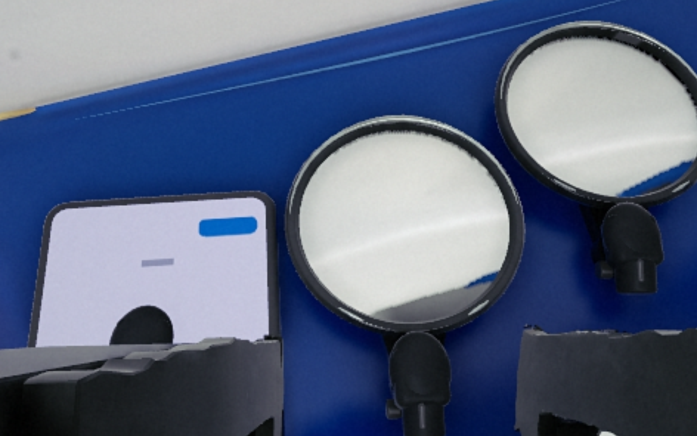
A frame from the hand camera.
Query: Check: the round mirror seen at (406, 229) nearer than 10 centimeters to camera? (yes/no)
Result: No.
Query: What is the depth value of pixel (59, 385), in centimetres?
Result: About 2.7 centimeters.
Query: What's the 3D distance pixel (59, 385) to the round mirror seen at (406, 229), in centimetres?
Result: About 18.1 centimeters.
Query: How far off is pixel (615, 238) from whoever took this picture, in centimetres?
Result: About 20.0 centimeters.
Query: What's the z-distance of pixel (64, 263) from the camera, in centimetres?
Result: About 20.3 centimeters.
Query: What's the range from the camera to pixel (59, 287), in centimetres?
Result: About 19.9 centimeters.
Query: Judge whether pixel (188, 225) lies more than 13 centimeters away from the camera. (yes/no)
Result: Yes.
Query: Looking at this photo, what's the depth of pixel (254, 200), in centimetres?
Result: About 21.3 centimeters.
